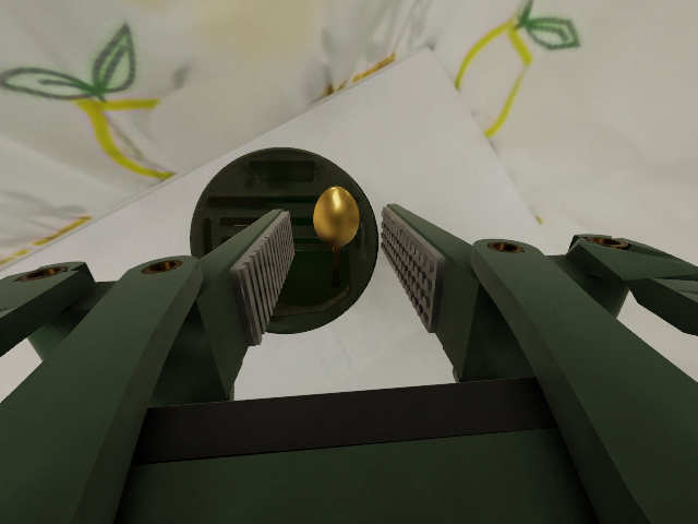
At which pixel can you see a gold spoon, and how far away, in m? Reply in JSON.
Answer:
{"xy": [337, 221], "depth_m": 0.146}

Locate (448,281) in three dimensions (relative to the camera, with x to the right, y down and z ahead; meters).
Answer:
(0.023, 0.004, 0.057)

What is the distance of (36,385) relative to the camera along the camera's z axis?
0.83 inches

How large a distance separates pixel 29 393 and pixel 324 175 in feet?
0.630

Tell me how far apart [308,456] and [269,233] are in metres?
0.072

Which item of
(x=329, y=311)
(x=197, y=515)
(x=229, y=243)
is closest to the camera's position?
(x=197, y=515)

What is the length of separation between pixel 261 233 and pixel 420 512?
0.077 meters

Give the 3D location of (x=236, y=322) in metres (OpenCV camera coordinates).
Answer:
(-0.026, 0.014, 0.058)

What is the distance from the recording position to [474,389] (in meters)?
0.025

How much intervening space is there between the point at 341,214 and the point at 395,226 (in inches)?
2.21

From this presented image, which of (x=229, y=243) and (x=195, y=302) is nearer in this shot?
(x=195, y=302)

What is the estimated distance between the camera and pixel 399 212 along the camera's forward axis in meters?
0.101

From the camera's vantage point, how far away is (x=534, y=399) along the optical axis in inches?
0.92

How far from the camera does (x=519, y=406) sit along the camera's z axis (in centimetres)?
2.3

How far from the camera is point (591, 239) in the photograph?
4.9cm

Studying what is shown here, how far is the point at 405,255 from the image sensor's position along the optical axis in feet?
0.267

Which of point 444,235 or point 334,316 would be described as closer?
point 444,235

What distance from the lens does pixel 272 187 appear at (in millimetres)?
193
